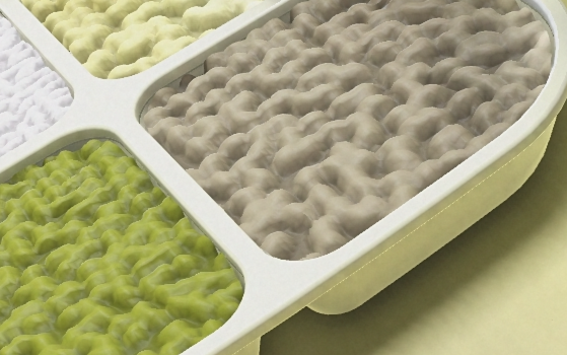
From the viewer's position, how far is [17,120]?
10.50 inches

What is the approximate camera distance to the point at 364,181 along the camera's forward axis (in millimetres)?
213

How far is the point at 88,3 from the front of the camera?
298 mm

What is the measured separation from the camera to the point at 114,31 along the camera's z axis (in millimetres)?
286

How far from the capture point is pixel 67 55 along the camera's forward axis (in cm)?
27.4

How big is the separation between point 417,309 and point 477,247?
0.68 inches

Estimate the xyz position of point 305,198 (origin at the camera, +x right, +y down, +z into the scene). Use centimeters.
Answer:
(0.4, 0.4, 21.8)

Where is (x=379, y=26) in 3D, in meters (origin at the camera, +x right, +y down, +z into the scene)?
(0.020, -0.031, 0.248)

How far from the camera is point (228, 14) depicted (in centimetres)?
27.4

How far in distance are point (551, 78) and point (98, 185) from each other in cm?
9.0

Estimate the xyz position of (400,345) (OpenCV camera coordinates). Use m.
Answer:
(0.020, 0.029, 0.206)

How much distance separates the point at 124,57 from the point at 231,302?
0.091 meters

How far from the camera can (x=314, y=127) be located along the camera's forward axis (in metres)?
0.231

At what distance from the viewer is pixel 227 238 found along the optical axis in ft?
0.686

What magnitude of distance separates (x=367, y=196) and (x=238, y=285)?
0.028 metres

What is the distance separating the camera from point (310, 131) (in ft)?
0.758

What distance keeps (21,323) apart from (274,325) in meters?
0.050

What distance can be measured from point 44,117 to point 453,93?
92mm
